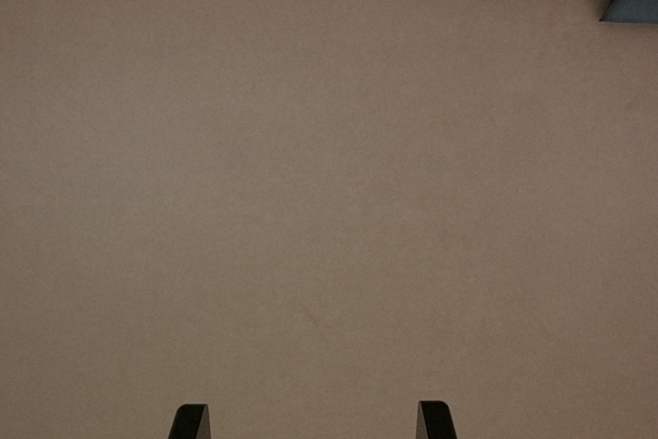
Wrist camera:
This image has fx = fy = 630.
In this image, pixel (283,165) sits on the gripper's left.
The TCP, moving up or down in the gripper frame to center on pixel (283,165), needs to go 26 millimeters down.
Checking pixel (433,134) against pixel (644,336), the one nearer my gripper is pixel (433,134).
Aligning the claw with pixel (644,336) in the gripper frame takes 222 millimeters right and 145 millimeters down.
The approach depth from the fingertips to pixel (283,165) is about 270 millimeters.
